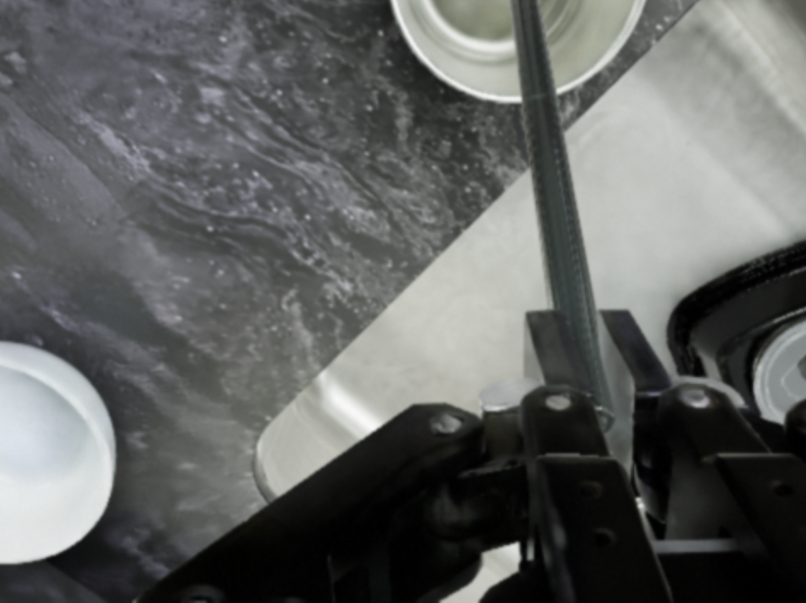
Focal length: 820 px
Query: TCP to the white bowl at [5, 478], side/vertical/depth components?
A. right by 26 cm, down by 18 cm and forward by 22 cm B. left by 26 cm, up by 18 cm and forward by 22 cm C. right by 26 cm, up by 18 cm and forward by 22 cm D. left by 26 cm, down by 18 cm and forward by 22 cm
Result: D
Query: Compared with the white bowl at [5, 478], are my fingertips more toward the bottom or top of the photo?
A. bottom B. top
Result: B
